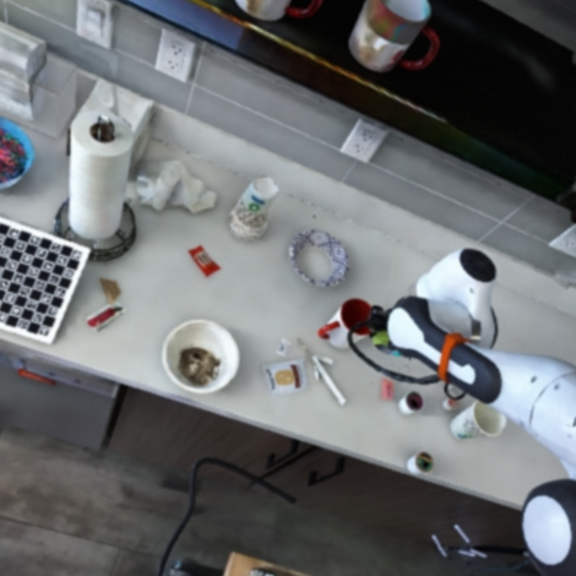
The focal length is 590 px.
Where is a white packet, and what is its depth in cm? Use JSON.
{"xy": [291, 375], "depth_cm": 129.3}
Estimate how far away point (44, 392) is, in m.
1.360
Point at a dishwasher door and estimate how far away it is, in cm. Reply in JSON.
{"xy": [54, 401], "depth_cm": 140.7}
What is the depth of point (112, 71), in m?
1.295
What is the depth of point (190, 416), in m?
1.361
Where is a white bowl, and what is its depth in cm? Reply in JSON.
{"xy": [194, 358], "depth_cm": 123.3}
